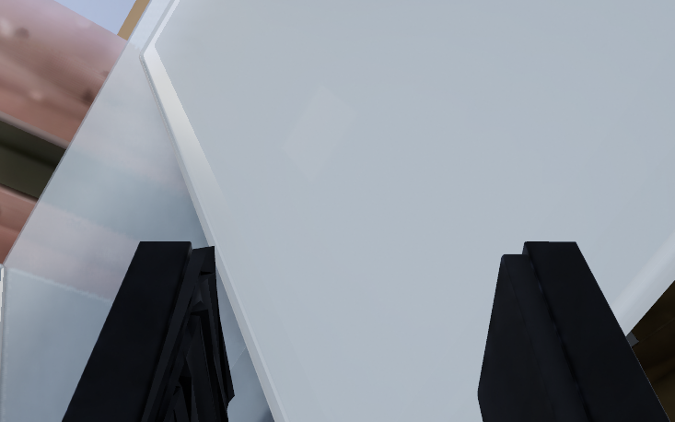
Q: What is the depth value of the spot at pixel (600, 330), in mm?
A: 73 millimeters.
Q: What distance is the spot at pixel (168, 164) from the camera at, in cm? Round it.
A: 35 centimeters.
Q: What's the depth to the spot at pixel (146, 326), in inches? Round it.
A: 3 inches.
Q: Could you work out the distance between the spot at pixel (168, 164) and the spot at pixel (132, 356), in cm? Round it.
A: 29 centimeters.
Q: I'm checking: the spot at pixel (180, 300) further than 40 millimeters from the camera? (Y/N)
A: Y.
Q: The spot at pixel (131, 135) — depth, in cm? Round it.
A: 42 centimeters.
